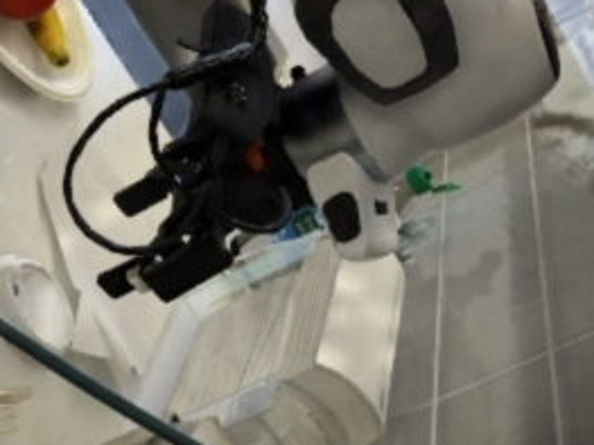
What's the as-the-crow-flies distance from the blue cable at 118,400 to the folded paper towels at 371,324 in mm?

roughly 380 mm

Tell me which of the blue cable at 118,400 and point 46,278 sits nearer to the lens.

The blue cable at 118,400, it seems.

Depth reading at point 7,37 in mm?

Its depth is about 1140 mm.

